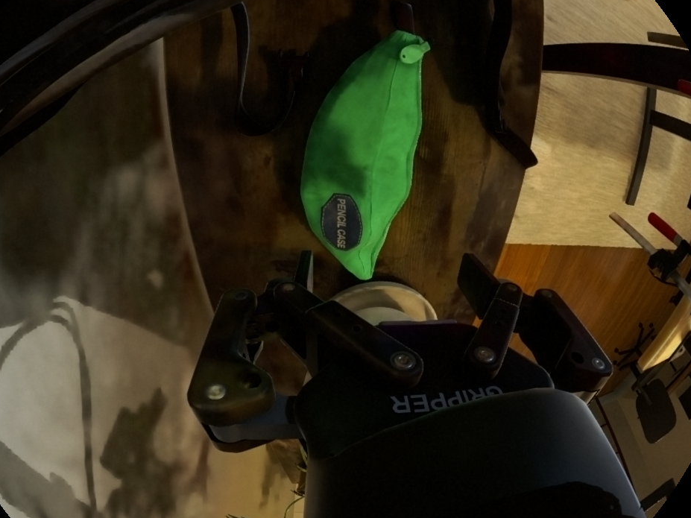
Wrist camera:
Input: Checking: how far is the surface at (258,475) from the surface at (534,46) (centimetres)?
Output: approximately 92.4 centimetres
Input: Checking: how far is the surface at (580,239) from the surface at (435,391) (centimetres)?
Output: approximately 165.5 centimetres
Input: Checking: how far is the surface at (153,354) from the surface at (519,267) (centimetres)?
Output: approximately 149.9 centimetres
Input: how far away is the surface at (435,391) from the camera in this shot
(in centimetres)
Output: approximately 7.0 centimetres
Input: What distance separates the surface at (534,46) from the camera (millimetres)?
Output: approximately 172 millimetres
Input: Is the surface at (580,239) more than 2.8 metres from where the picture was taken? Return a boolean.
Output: false
